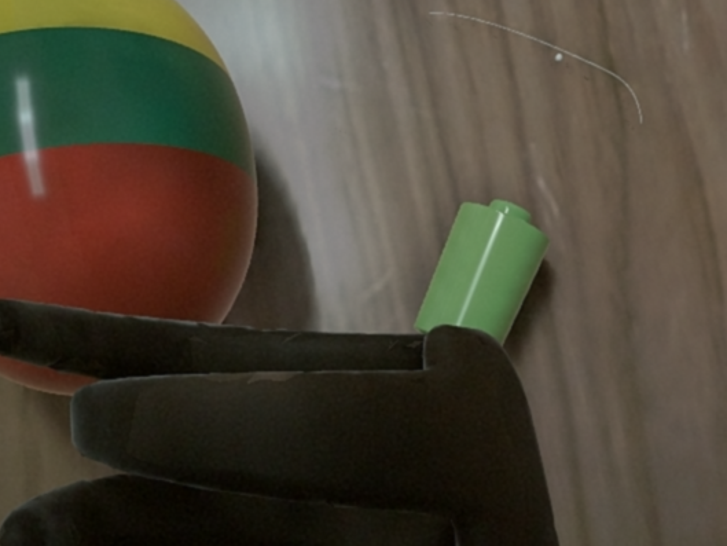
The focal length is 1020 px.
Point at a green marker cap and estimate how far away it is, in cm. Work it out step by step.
Pixel: (510, 257)
Endpoints: (439, 257), (527, 292)
Apparent size = sqrt((527 - 439)^2 + (292 - 257)^2) = 95 px
Actual size: about 1.7 cm
Distance = focal length * actual size / apparent size = 1020 * 1.7 / 95 = 18.3 cm
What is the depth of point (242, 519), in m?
0.082
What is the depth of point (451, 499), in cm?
6.5
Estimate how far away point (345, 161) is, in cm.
19.4
